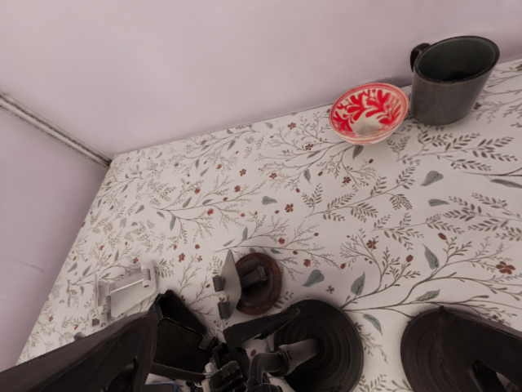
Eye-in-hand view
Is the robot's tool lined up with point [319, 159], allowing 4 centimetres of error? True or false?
False
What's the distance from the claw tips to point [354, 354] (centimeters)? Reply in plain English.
The distance from the fingertips to point [354, 354] is 26.0 centimetres.
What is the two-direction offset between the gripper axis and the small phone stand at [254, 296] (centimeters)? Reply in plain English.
The alignment correction needed for the small phone stand at [254, 296] in the gripper frame is 2.2 centimetres to the left and 15.6 centimetres down.
